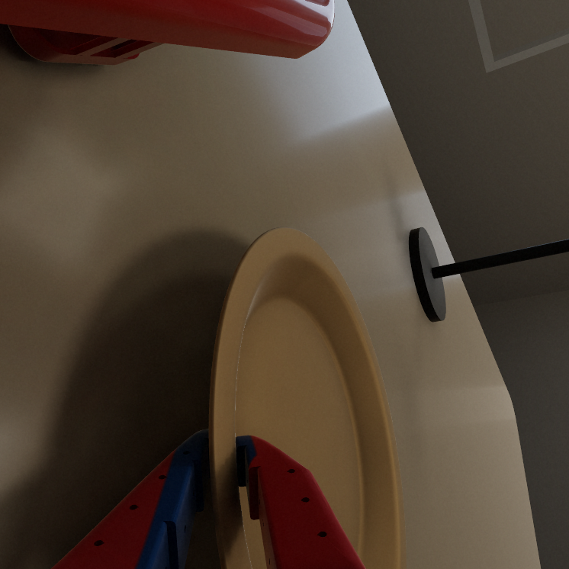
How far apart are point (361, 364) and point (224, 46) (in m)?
0.177

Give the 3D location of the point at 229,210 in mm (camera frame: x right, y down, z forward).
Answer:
(-23, -31, 207)

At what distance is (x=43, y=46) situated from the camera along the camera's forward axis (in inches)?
4.83

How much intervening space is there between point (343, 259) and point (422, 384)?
17.0 cm

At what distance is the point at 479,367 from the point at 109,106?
2.343ft

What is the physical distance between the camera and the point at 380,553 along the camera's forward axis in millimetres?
215

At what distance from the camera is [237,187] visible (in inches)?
8.54

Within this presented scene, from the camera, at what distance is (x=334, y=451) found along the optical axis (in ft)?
0.692

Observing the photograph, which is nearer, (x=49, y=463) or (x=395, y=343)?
(x=49, y=463)

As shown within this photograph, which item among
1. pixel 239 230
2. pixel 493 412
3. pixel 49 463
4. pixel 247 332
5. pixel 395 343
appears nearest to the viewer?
pixel 49 463

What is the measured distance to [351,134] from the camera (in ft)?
1.298

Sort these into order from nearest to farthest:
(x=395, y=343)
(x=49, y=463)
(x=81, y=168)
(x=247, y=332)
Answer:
(x=49, y=463)
(x=81, y=168)
(x=247, y=332)
(x=395, y=343)

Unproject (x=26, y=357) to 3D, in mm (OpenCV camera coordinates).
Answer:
(-59, 17, 114)

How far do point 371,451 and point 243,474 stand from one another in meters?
0.132

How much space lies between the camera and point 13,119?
12.3 cm

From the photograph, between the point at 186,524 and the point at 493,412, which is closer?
the point at 186,524

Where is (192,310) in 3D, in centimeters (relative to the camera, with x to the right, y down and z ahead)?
(-3.2, 0.9, 17.2)

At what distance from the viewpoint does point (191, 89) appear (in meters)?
0.199

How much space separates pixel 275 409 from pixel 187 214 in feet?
0.247

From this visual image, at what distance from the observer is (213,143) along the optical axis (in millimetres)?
207

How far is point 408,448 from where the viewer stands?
0.359 meters

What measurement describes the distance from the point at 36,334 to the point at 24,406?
1.6cm

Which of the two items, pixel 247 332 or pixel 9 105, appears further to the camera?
pixel 247 332
